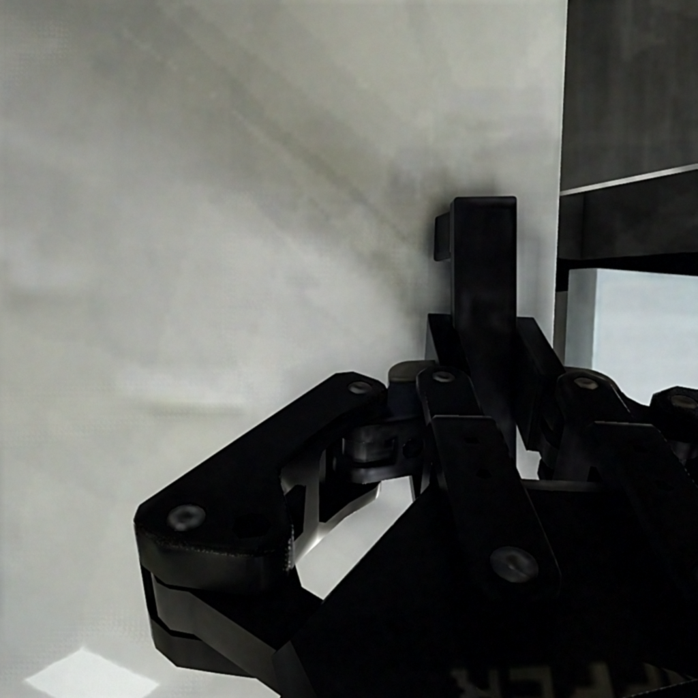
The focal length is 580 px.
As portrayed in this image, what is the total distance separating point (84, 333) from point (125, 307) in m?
0.015

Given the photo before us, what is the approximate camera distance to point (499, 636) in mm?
71

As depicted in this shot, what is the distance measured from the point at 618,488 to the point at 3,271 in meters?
0.180

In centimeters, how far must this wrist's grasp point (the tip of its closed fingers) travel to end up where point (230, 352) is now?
7.6

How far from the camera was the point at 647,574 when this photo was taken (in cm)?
7.8

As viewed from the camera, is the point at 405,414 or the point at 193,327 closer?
the point at 405,414

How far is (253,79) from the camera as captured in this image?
0.176m

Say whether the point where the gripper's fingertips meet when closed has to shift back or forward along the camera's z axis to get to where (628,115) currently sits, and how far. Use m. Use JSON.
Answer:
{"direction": "forward", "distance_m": 0.070}

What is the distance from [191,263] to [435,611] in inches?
5.35

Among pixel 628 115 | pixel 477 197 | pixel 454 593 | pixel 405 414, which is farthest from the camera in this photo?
pixel 628 115

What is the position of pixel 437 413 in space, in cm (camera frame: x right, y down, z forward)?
(1.7, 1.2, 11.2)

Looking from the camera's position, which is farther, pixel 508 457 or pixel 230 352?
pixel 230 352

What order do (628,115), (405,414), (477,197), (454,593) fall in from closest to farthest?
1. (454,593)
2. (405,414)
3. (477,197)
4. (628,115)

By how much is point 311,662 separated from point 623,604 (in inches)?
1.62

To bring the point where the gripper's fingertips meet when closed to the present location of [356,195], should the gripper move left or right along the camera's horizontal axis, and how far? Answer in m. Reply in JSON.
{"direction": "left", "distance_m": 0.035}

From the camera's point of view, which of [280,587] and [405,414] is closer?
[280,587]

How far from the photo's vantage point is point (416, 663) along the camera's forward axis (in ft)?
0.223

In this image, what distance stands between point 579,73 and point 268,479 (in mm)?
252

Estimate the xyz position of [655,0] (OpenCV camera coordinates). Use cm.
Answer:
(12.2, -13.9, 23.0)

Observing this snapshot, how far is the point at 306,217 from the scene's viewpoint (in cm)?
17.9

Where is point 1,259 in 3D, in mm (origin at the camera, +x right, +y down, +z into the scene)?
(-108, -28, 180)

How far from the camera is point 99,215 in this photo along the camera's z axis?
0.179 m

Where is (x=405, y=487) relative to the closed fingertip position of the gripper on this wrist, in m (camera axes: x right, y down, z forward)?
(-0.020, 0.045, 0.014)

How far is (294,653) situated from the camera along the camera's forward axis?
6.9cm

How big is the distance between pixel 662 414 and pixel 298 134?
0.127 m

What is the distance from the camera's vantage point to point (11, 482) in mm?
184

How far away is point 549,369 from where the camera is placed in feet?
0.446
